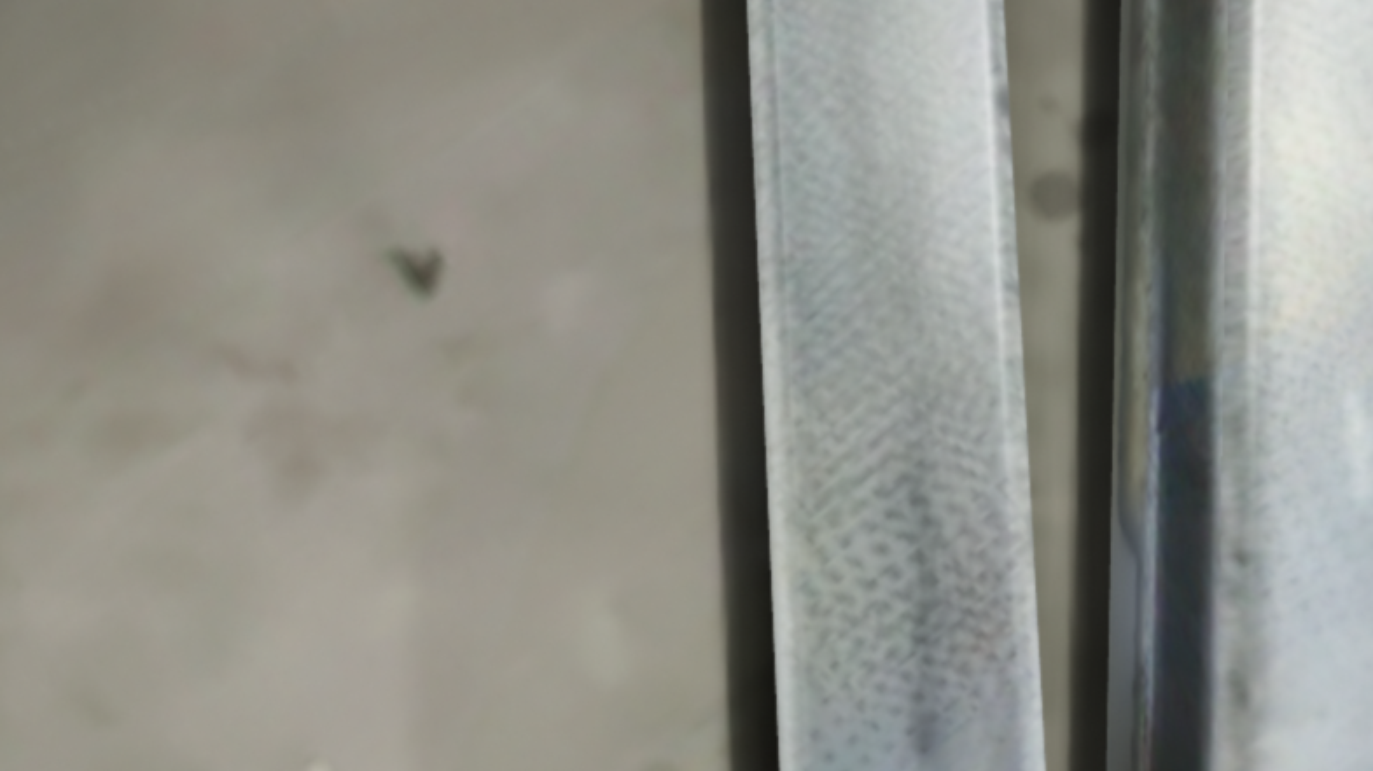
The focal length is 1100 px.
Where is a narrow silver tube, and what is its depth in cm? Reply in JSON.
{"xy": [922, 546], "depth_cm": 9.8}
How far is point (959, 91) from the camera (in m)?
0.100
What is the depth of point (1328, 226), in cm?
9.6
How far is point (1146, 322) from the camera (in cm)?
10.9
